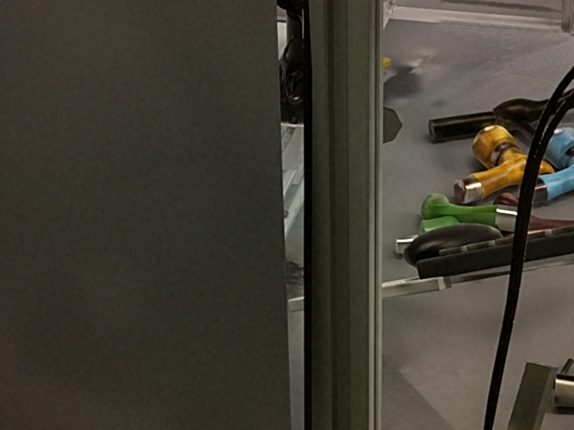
The camera depth at pixel <503, 324> is 2.8 ft.
From the lens, pixel <440, 7> is about 6.9 ft away.
The camera sees pixel <427, 389> at a depth of 4.9 ft.
Judging by eye, the keyboard at <464, 262> is 3.1 ft from the camera.
The depth of the orange faucet at <498, 151> is 5.8 ft.
The camera depth at pixel <90, 248> is 2.9 ft.
Pixel <463, 407> lies at roughly 4.8 ft from the camera.
The distance between the lens and pixel <564, 315> is 5.2 ft.
